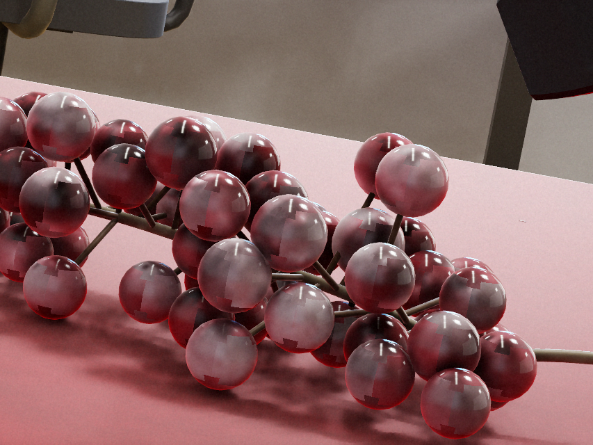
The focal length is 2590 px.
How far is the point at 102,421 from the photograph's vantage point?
59.6cm

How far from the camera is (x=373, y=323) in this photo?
63.8cm

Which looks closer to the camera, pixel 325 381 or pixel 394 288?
pixel 394 288

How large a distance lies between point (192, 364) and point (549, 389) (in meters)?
0.120

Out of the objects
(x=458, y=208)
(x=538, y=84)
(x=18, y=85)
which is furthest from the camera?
(x=18, y=85)

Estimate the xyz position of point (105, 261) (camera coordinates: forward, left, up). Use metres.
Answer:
(0.763, 0.056, -0.012)

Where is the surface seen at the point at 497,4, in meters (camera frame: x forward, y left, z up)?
(0.469, -0.036, 0.040)

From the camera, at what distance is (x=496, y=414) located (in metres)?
0.669

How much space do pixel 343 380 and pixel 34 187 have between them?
0.095 m

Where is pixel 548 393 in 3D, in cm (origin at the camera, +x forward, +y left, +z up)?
(70.2, -6.8, -4.6)

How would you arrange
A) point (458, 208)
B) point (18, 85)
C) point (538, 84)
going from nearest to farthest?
1. point (538, 84)
2. point (458, 208)
3. point (18, 85)

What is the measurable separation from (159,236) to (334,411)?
18.3 centimetres

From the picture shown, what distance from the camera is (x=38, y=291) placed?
2.211 ft

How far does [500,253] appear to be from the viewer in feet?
2.917

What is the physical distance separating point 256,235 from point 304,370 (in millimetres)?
55

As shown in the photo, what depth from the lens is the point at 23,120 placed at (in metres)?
0.698

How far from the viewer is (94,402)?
0.610 metres

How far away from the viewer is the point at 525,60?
1.532ft

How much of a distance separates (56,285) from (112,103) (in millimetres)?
390

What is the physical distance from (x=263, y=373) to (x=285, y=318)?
0.041 metres

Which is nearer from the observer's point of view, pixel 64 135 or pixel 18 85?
pixel 64 135

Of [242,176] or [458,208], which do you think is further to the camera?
[458,208]

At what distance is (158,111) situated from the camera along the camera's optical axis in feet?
3.474
